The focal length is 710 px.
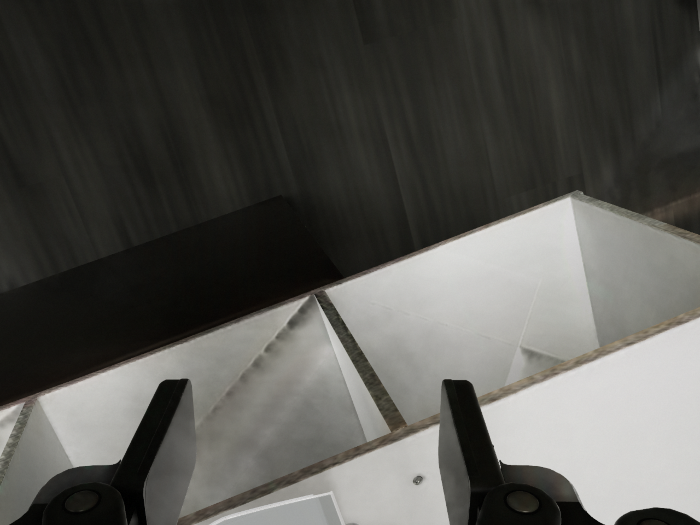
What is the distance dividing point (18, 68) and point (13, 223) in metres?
0.248

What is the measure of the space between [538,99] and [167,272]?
747mm

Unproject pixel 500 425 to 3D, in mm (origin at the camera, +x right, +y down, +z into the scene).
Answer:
(99, 107, 468)

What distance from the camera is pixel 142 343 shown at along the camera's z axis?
77.6 cm

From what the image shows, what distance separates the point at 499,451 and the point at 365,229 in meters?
0.853

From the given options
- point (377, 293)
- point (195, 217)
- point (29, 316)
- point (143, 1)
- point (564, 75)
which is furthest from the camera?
point (564, 75)

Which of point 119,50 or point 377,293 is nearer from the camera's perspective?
point 377,293

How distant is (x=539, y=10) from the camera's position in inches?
49.75

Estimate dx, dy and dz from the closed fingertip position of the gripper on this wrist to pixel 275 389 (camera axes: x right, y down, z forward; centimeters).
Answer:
(-7.2, 10.3, 59.7)

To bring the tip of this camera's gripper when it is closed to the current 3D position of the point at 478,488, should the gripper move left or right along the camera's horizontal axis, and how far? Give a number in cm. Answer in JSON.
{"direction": "right", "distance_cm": 2.9}

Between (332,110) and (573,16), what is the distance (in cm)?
47.1

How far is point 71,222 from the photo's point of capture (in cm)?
118.3

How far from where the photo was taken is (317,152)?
4.080ft

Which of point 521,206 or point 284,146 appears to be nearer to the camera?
point 284,146

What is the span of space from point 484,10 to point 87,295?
0.814 meters

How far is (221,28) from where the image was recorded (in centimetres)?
115.3

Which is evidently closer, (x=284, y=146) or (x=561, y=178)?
(x=284, y=146)

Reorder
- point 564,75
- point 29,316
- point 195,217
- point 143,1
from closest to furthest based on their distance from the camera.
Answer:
point 29,316 → point 143,1 → point 195,217 → point 564,75

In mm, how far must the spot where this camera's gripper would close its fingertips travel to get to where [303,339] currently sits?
592

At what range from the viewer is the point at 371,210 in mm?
1296

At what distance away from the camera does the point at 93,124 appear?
114.9 centimetres

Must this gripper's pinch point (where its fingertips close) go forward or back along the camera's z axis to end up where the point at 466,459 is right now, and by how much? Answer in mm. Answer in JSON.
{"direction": "back", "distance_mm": 35}

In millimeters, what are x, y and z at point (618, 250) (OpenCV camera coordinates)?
(268, -12, 711)

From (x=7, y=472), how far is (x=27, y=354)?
1.020 ft

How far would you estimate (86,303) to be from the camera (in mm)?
985

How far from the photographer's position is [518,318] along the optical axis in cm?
79.9

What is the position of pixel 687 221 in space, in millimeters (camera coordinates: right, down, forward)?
(692, -85, 1455)
